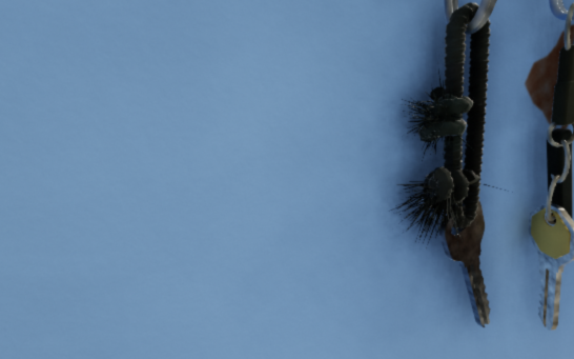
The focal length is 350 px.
true distance the spot at (274, 192) to the dark key at (451, 196): 5cm
lens-to-dark key at (451, 196) distance: 11cm
the spot at (482, 124)–the spot at (26, 68) distance: 12cm
proximity winner the spot at (26, 68) vs the spot at (539, 53): The spot at (26, 68)
depth of the spot at (274, 192): 10cm
farther from lens, the spot at (136, 145) or the spot at (545, 0): The spot at (545, 0)
depth reading for the spot at (482, 124): 11cm
